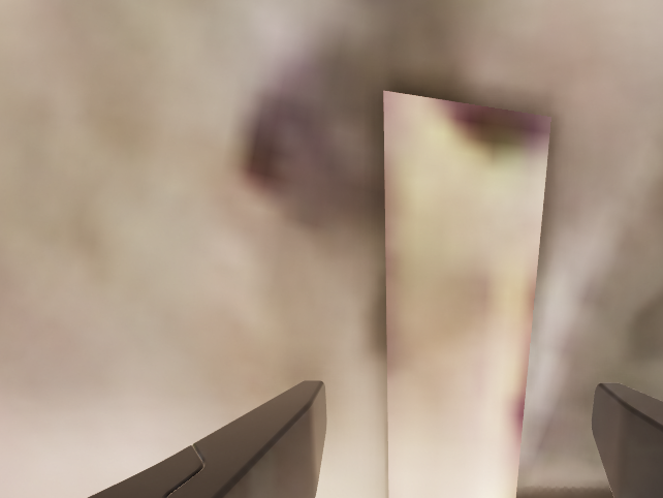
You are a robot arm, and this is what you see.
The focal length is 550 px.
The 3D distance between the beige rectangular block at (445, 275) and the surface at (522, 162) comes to 26 millimetres.
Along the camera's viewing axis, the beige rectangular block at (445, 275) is 106 millimetres out.
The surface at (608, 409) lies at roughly 91 millimetres from the camera.
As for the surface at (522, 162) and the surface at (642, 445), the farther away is the surface at (522, 162).
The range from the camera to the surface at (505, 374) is 109 millimetres.
